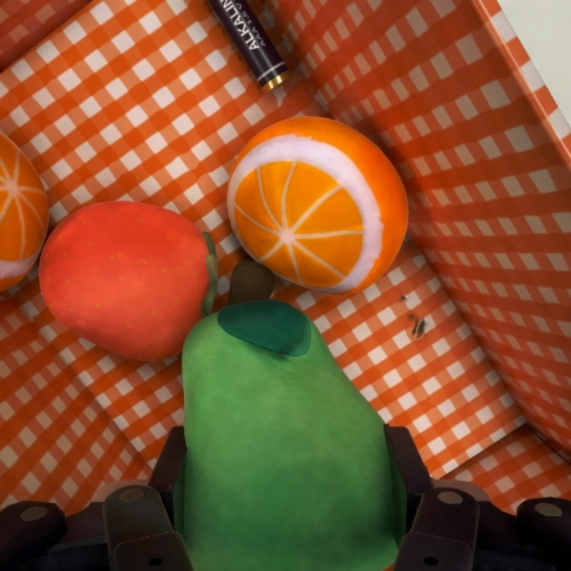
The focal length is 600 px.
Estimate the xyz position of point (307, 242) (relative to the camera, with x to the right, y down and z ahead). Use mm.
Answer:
(6, -12, 171)

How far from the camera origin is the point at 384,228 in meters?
0.169

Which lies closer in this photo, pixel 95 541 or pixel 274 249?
pixel 95 541

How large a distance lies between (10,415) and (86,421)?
3.2cm

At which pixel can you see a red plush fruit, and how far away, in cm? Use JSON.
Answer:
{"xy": [127, 253], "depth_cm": 16.8}

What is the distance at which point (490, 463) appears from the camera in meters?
0.221

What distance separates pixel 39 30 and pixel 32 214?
6.1 cm

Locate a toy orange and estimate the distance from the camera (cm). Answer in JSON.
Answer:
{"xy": [290, 199], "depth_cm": 16.5}

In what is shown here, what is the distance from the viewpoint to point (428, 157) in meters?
0.160

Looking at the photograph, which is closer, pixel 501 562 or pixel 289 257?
pixel 501 562

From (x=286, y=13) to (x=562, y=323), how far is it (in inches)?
4.72

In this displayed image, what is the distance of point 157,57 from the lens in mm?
198

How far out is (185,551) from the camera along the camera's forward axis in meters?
0.102

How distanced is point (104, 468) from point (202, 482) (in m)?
0.077

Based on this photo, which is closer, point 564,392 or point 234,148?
point 564,392

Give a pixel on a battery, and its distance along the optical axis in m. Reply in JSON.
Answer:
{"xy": [264, 64], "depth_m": 0.190}

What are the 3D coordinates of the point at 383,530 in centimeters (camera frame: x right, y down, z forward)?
(2.4, 6.0, 14.7)

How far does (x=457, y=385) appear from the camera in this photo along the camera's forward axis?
220 mm

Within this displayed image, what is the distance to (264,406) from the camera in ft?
0.491

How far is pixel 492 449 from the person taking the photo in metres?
0.225
